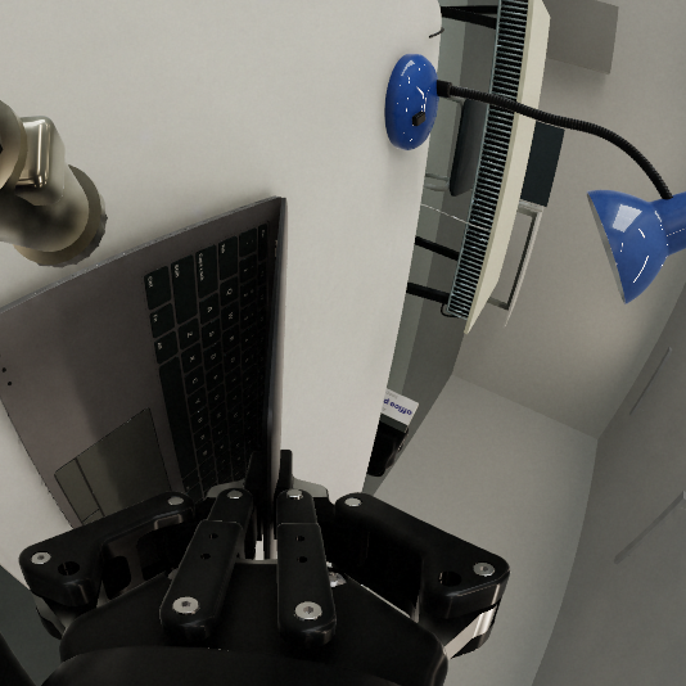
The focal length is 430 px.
how far away is the blue desk lamp at pixel (669, 225) from the camera in this shot
31.0 cm
Depth ordering question: point (12, 538) in front of point (143, 531) relative to the camera? Answer yes or no.
no
Which one is more in the foreground, point (174, 113) or the long cream slab at pixel (492, 194)?
point (174, 113)
what depth is point (201, 404) at
29.1 cm
I'm wondering how far the blue desk lamp at pixel (669, 225) is from point (174, 113).
40.5 cm
How far away does point (219, 293) sit from the point where this was shot?
26.5 cm
